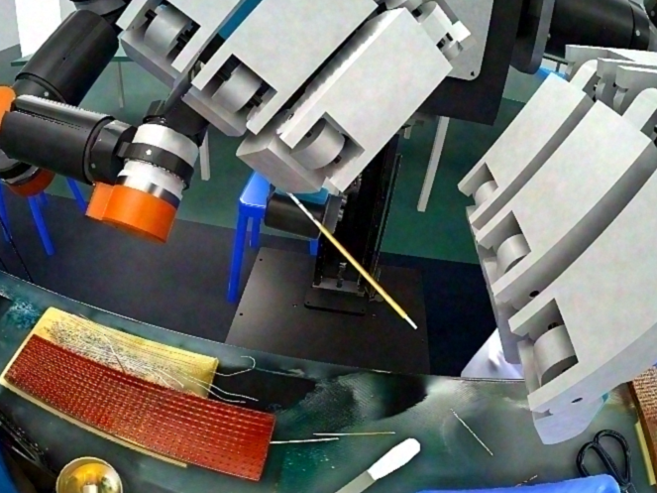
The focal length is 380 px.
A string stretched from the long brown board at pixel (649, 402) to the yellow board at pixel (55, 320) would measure 33.2 inches.
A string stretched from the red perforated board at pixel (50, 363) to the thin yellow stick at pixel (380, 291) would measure 16.9 inches.
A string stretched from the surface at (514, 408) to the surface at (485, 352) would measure 32.3 inches.
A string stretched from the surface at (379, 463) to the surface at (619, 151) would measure 14.6 inches.
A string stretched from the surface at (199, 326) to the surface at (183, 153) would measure 44.8 inches.
